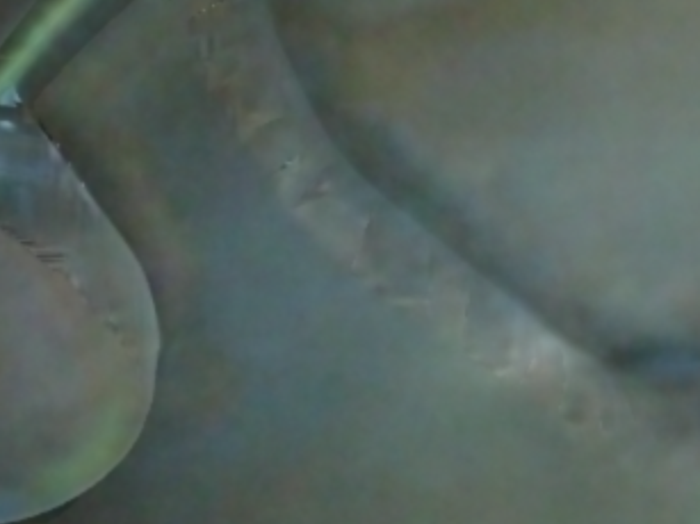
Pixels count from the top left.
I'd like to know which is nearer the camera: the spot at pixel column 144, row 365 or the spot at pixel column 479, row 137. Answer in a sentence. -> The spot at pixel column 144, row 365 is closer to the camera.
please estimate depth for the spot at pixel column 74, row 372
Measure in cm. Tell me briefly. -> 11.9 centimeters or so.
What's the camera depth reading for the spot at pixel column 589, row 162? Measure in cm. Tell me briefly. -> About 20.4 centimeters.
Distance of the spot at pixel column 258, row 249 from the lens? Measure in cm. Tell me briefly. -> Looks like 18.0 centimeters.
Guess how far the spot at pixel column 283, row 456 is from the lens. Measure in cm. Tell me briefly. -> Roughly 18.2 centimeters.
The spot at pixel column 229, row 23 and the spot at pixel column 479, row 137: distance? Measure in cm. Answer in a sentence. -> My estimate is 3.4 centimeters.
